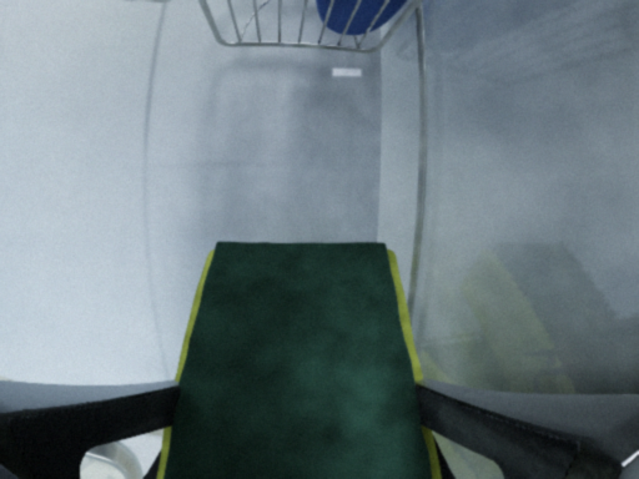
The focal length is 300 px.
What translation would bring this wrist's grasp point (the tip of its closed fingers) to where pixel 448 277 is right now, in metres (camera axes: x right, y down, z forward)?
(0.054, -0.034, 0.022)

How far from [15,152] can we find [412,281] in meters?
0.294

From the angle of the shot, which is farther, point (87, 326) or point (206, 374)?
point (87, 326)

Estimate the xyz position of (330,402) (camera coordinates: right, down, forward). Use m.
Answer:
(0.002, 0.038, 0.064)

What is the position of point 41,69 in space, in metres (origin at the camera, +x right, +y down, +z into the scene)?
(-0.216, -0.132, 0.136)

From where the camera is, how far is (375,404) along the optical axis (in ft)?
0.207

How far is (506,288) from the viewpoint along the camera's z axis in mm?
74

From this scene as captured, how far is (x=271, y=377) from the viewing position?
0.068 metres

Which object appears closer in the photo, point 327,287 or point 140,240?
point 327,287

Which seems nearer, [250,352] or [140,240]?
[250,352]

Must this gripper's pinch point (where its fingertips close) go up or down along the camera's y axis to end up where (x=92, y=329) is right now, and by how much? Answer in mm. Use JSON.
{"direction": "down", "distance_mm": 21}

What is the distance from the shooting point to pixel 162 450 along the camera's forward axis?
0.055 metres

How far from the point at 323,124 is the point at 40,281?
246mm

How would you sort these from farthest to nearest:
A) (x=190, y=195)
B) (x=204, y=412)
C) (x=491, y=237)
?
(x=190, y=195) → (x=491, y=237) → (x=204, y=412)

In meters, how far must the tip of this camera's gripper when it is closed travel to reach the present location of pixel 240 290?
0.038

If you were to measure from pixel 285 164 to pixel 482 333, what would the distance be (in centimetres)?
14.1

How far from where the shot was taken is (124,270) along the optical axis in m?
0.175

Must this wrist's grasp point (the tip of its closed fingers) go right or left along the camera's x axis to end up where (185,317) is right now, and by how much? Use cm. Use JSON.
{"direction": "left", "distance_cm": 8.5}

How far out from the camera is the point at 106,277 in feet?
0.570

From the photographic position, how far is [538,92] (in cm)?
5.6

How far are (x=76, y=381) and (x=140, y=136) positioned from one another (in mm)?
213

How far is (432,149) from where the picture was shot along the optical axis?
11.7cm

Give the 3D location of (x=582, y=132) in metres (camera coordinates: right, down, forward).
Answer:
(0.057, -0.023, 0.045)

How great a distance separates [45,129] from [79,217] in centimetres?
7.7

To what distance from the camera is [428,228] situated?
12.3cm

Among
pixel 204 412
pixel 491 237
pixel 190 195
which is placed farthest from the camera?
pixel 190 195

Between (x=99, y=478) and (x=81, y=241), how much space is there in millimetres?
175
